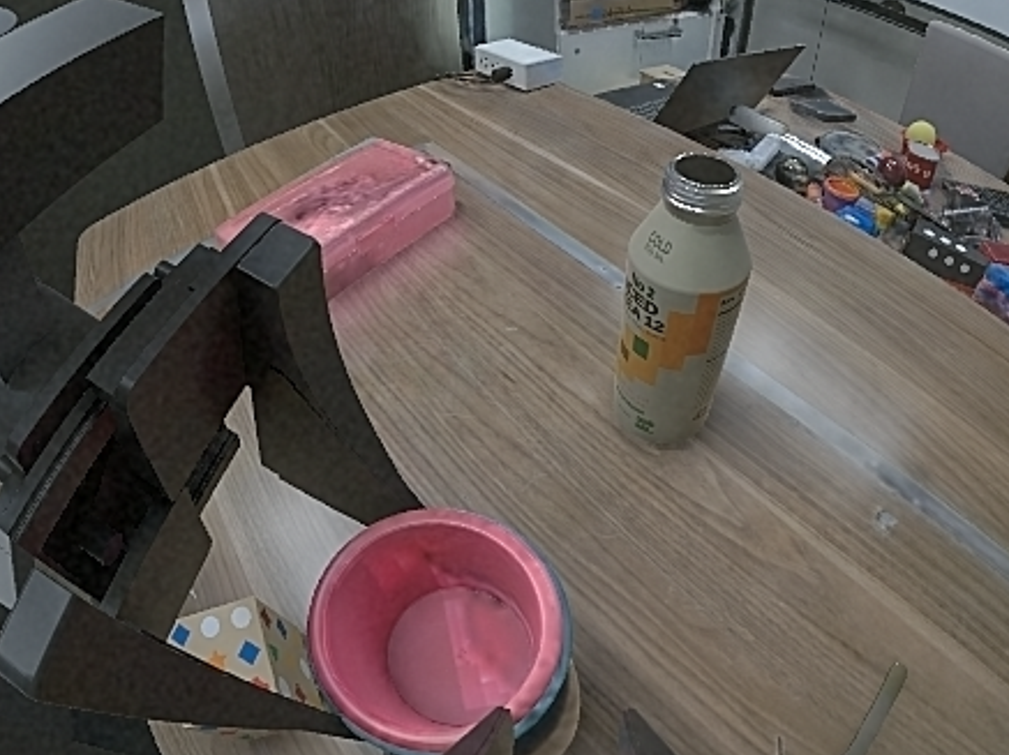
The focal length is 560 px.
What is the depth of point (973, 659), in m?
0.239
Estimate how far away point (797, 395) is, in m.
0.387
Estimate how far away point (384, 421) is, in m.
0.364
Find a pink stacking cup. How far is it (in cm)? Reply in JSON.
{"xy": [458, 631], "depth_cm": 16.8}
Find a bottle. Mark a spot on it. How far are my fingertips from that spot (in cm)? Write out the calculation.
Where the fingertips would meet: at (566, 720), depth ≈ 9.6 cm
Bottle: at (666, 368), depth ≈ 30.3 cm
Forward = object depth - fingertip depth = 30.3 - 9.6 = 20.7 cm
Right of the fingertips ≈ 4.9 cm
Down from the fingertips ≈ -5.8 cm
Distance = sqrt(forward^2 + right^2 + down^2) = sqrt(20.7^2 + 4.9^2 + (-5.8)^2) = 22.0 cm
